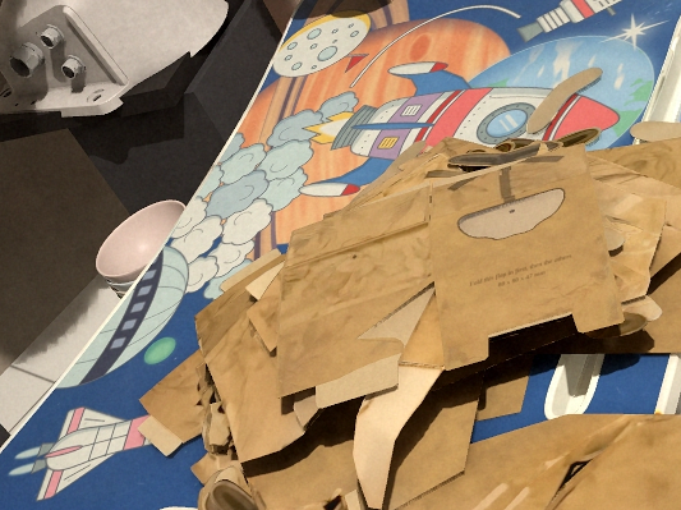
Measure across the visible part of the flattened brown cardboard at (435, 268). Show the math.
Actual size ~ 16.2 cm
Edge pixels: (277, 313), (601, 221)
Size in the image = sqrt((601 - 277)**2 + (313 - 221)**2) = 337 px
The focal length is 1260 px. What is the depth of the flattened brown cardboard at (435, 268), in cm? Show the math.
Depth = focal length * actual size / size in the image = 1260 * 16.2 / 337 = 60.6 cm
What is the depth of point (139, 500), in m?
0.645
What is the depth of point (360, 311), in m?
0.588
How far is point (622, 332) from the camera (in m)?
0.541
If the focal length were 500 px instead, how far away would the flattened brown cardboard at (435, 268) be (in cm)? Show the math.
Depth = focal length * actual size / size in the image = 500 * 16.2 / 337 = 24.0 cm
